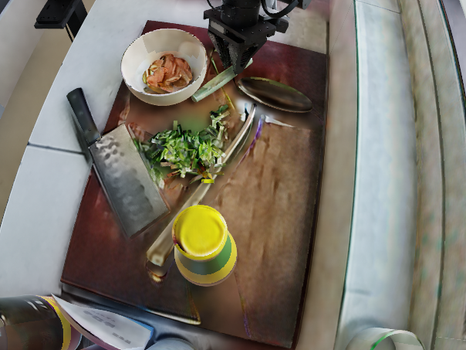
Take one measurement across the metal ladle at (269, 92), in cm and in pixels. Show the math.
Real span ~ 13.5 cm
Opposite edges: (237, 82), (313, 107)
Span in the image = sqrt((313 - 237)**2 + (107 - 82)**2) = 80 px
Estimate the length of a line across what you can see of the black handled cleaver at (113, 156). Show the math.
Real span ~ 7.2 cm
Opposite edges: (95, 166), (134, 146)
Span in the image = sqrt((134 - 95)**2 + (166 - 146)**2) = 44 px
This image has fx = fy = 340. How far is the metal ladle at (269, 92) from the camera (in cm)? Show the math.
Depth = focal length * real span / span in the image = 340 * 13.5 / 80 = 57.4 cm
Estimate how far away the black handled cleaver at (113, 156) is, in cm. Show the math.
Depth = focal length * real span / span in the image = 340 * 7.2 / 44 = 55.6 cm
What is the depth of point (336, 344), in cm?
31.9
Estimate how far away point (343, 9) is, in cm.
53.1
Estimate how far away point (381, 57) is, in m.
0.432
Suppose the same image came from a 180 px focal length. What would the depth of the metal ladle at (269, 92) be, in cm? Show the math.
Depth = focal length * real span / span in the image = 180 * 13.5 / 80 = 30.4 cm
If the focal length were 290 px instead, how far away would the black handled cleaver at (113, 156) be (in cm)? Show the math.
Depth = focal length * real span / span in the image = 290 * 7.2 / 44 = 47.5 cm
